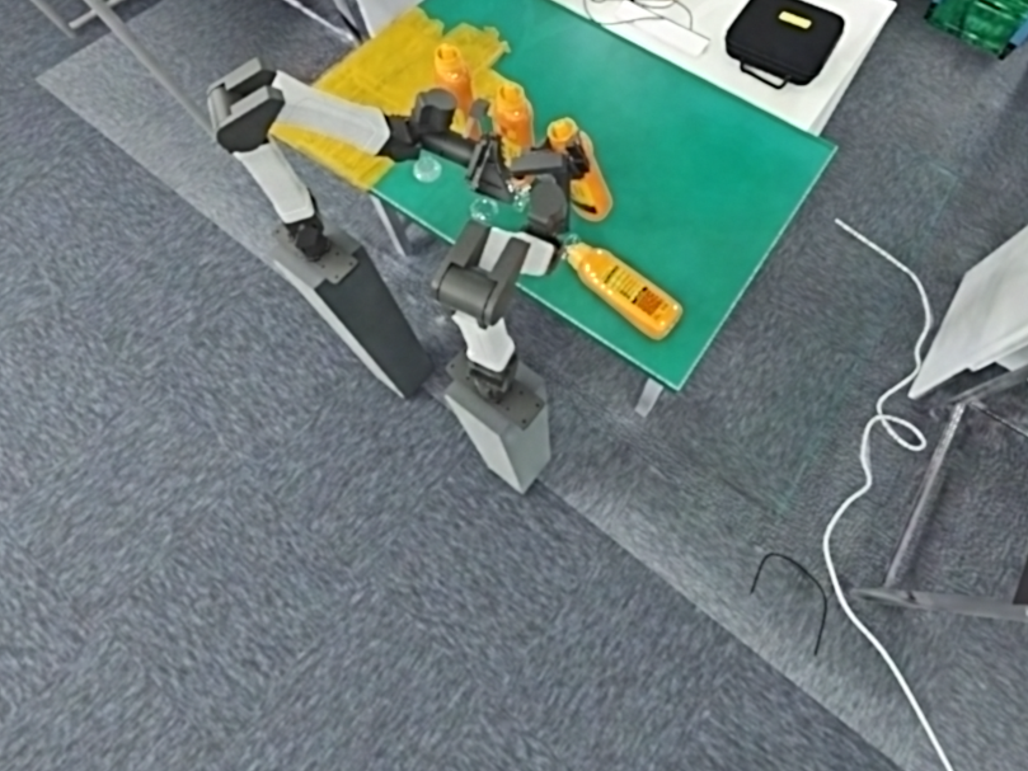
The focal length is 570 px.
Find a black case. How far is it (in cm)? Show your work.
Position in the image: (783, 37)
Endpoints: (735, 15), (828, 62)
Size in the image = sqrt((828 - 735)^2 + (62 - 15)^2) = 104 px
True size ≈ 27.5 cm
Distance from the camera = focal length * true size / size in the image = 570 * 27.5 / 104 = 150.7 cm
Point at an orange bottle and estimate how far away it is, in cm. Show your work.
Position in the image: (655, 320)
Endpoints: (572, 251), (672, 326)
Size in the image = sqrt((672 - 572)^2 + (326 - 251)^2) = 125 px
True size ≈ 27.2 cm
Distance from the camera = focal length * true size / size in the image = 570 * 27.2 / 125 = 124.0 cm
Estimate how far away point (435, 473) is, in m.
1.825
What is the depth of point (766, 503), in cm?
182.3
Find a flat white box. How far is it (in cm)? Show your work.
Position in the image: (681, 34)
Endpoints: (619, 7), (703, 48)
Size in the image = sqrt((703 - 619)^2 + (48 - 7)^2) = 93 px
True size ≈ 27.9 cm
Distance from the camera = focal length * true size / size in the image = 570 * 27.9 / 93 = 171.0 cm
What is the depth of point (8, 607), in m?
1.631
